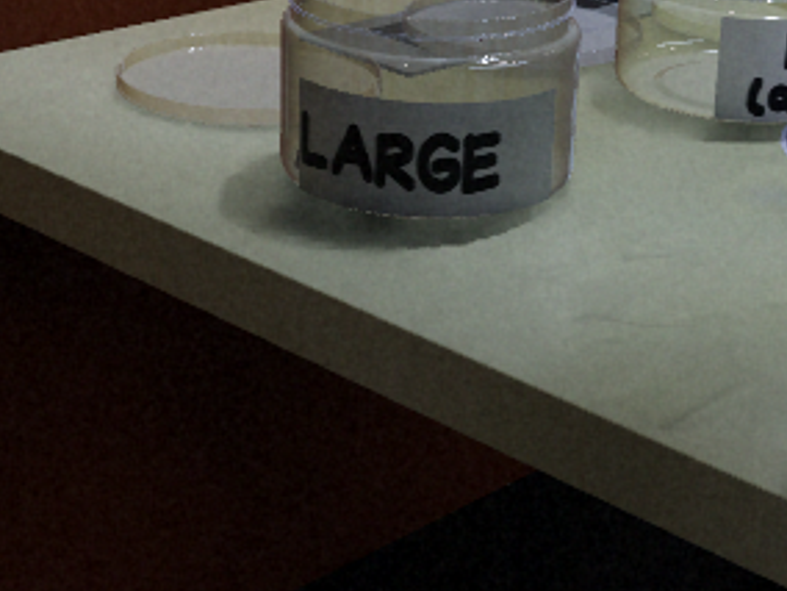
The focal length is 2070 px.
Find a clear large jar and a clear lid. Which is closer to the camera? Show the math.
Clear large jar: at (367, 120), depth ≈ 66.4 cm
Clear lid: at (242, 87), depth ≈ 79.1 cm
Depths: 66.4 < 79.1
Closer to the camera: clear large jar
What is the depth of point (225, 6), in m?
0.904
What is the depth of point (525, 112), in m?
0.675
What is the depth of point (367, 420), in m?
1.055
